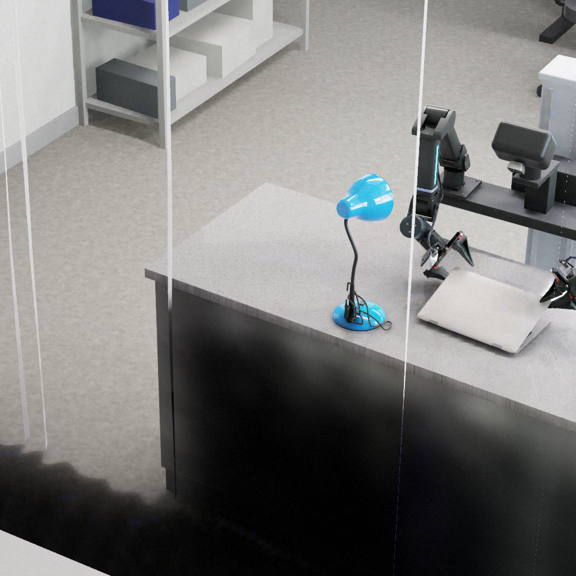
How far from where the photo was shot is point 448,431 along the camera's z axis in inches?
177.79

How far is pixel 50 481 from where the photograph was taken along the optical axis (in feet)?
17.397

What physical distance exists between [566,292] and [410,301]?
428 millimetres

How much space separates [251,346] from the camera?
188.26 inches

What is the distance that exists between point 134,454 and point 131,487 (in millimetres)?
169

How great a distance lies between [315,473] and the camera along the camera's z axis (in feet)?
15.967

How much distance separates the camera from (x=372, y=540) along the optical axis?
15.948ft

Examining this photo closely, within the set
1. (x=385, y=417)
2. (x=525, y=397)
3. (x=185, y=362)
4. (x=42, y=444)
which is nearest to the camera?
(x=525, y=397)

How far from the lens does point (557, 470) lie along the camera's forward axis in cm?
437.1

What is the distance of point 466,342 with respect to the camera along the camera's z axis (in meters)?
4.546

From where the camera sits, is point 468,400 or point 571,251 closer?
point 468,400

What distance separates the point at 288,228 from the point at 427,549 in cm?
102.8

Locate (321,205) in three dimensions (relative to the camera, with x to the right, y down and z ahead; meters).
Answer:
(0.101, -0.249, 5.177)

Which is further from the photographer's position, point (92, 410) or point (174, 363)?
point (92, 410)

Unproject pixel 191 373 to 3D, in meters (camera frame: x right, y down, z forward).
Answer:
(-0.280, 0.247, 4.967)

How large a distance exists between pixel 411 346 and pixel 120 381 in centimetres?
154.1

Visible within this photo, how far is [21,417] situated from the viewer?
18.340 ft
